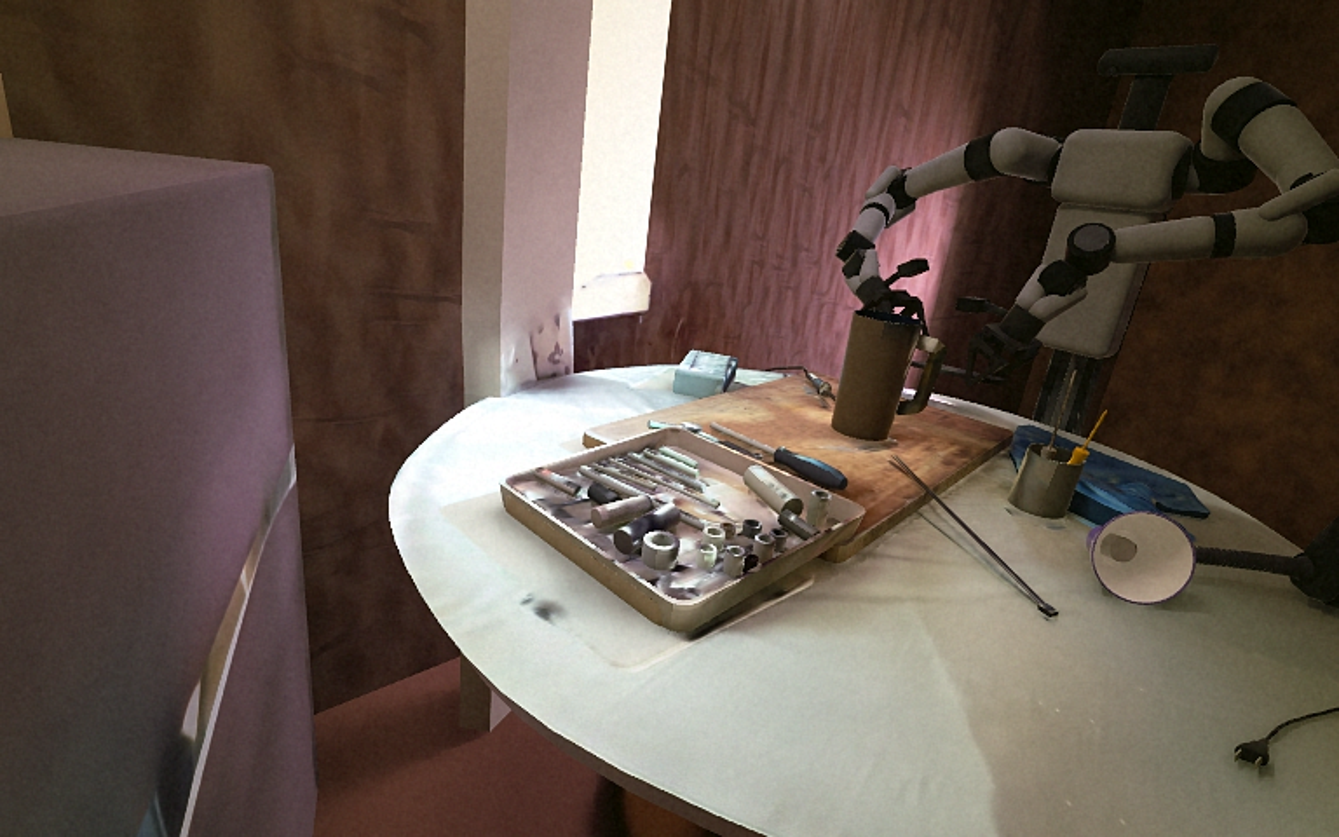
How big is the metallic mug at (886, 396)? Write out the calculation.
Real span ~ 21.7 cm
Edges: (878, 441), (903, 315)
Apparent span = sqrt((903 - 878)**2 + (441 - 315)**2) = 128 px
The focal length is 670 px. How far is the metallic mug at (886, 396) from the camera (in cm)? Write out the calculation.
Depth = focal length * real span / apparent span = 670 * 21.7 / 128 = 113.6 cm
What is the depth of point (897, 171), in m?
1.514
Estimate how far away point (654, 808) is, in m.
1.257
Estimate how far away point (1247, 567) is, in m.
0.822
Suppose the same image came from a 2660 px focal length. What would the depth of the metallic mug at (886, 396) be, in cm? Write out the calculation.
Depth = focal length * real span / apparent span = 2660 * 21.7 / 128 = 451.0 cm
